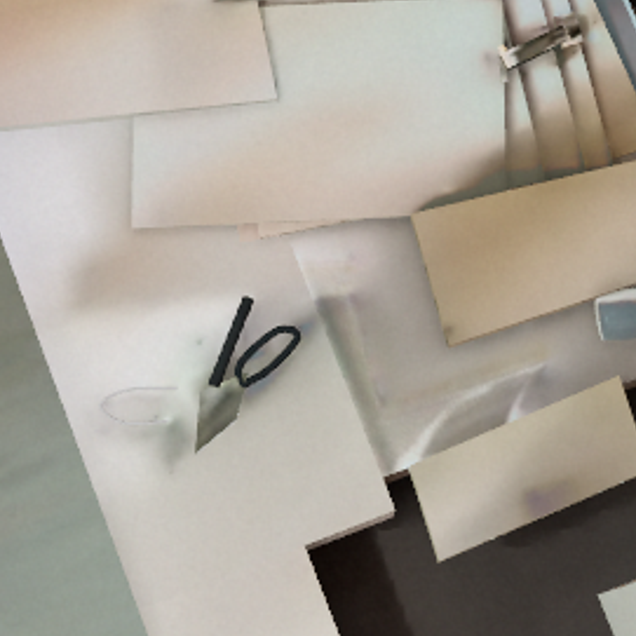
How far off is the flat rectangular sheet @ column 407, row 80 from whoever took this picture in metres? Relative to the camera, the flat rectangular sheet @ column 407, row 80 sits at a depth of 2.53m.
Give the depth of pixel column 73, row 34 relative to the camera. [metres] From the viewpoint of this photo, pixel column 73, row 34 is 2.54m away.
Next, the distance between the wooden offcut @ column 477, row 245 and the flat rectangular sheet @ column 407, row 80. [metres] Measured in 3D, the distance from the wooden offcut @ column 477, row 245 to the flat rectangular sheet @ column 407, row 80 is 0.21m.
What's the distance to the wooden offcut @ column 477, row 245 from the camera position in metres? The wooden offcut @ column 477, row 245 appears at a camera distance of 2.49m.
Range to pixel column 205, row 1 in metres? Seen from the camera, pixel column 205, row 1 lies at a depth of 2.55m.
Tell me the distance between the camera and pixel column 601, row 191. [metres] As far as I can tell, pixel column 601, row 191 is 2.50m from the camera.
What's the z-distance of pixel column 245, row 3 from the camera in metres? The distance between the lens and pixel column 245, row 3 is 2.55m.
Pixel column 601, row 191 to pixel column 278, row 116, how far in metres? The distance of pixel column 601, row 191 from pixel column 278, row 116 is about 0.39m.
